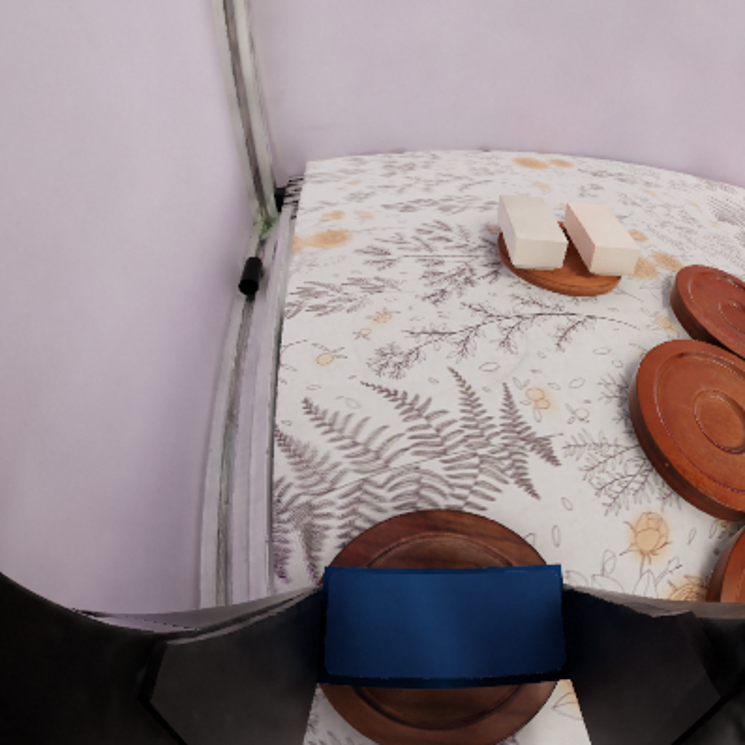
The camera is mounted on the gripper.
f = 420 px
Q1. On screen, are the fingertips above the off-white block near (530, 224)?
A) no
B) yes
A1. A

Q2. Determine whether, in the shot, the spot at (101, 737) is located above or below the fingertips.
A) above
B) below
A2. B

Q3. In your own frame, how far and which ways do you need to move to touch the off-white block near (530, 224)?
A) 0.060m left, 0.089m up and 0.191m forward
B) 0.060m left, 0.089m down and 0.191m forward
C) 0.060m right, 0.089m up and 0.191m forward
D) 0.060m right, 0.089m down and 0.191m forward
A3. C

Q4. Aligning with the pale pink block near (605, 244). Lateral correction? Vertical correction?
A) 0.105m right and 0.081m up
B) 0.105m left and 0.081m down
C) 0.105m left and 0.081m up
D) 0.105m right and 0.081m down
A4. A

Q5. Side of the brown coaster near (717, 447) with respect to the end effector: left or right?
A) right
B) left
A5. A

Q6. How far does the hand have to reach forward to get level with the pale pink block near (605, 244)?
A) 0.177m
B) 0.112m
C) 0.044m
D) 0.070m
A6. A

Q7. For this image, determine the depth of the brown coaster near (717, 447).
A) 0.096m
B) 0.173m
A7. B

